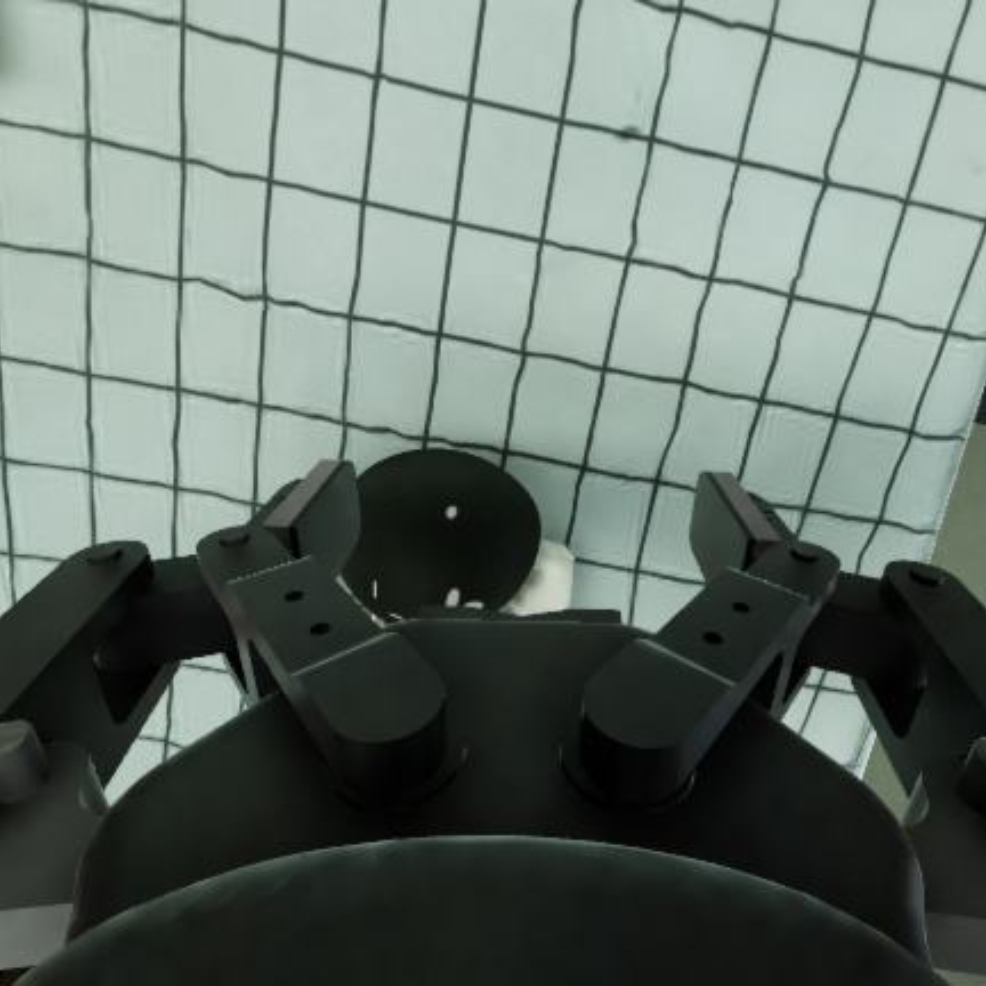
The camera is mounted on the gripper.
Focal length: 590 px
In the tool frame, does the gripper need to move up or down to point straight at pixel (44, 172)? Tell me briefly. It's up.
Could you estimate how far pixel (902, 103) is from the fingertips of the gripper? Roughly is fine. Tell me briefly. Straight-line range from the fingertips to pixel (902, 103): 9 inches.
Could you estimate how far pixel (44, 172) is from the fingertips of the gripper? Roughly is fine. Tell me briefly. Straight-line range from the fingertips to pixel (44, 172): 10 inches.
